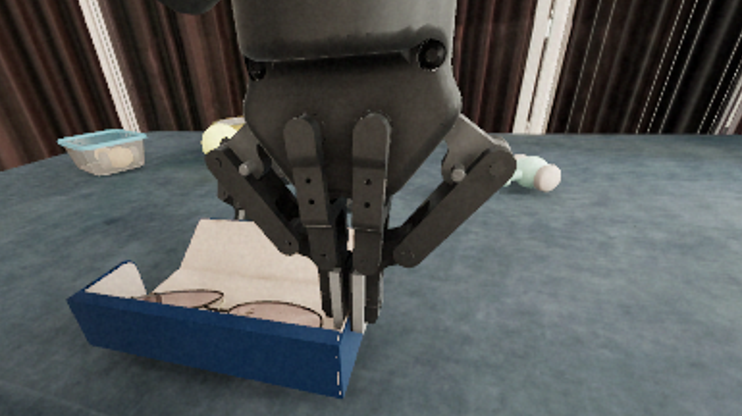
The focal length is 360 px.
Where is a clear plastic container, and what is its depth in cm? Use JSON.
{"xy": [85, 158], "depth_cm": 65.3}
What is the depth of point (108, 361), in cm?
24.3
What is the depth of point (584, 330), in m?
0.24
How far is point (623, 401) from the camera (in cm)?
19.0
